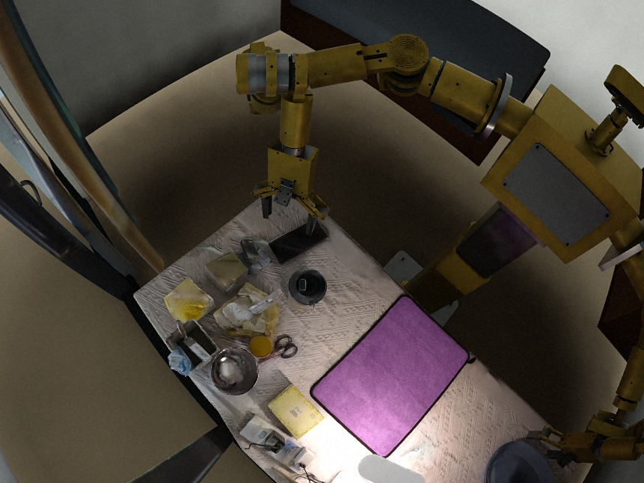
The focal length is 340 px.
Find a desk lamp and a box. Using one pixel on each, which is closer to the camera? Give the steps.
Desk lamp: pixel (380, 469), depth ≈ 49.5 cm
Box: pixel (227, 272), depth ≈ 86.3 cm
Comparison: 49.5 < 86.3
Closer: desk lamp
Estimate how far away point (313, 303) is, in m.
0.757
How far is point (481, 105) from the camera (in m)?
0.628
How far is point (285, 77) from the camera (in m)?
0.459
